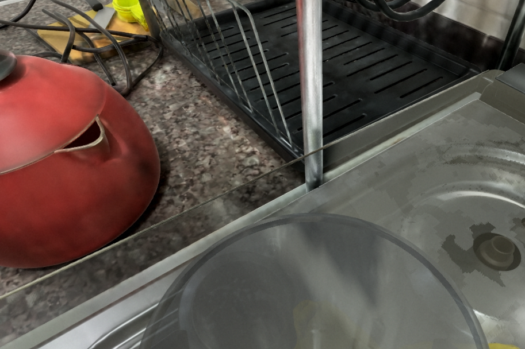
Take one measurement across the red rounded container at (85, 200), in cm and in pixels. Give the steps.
True size ~ 8.8 cm
Edges: (41, 160), (115, 238)
Size in the image = sqrt((115 - 41)**2 + (238 - 160)**2) = 108 px
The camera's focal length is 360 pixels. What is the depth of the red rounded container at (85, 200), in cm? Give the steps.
Depth = focal length * true size / size in the image = 360 * 8.8 / 108 = 29.3 cm
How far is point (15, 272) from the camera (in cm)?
31.3
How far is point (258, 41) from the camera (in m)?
0.251
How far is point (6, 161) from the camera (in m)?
0.245
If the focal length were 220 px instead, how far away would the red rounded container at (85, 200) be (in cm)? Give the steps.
Depth = focal length * true size / size in the image = 220 * 8.8 / 108 = 17.9 cm
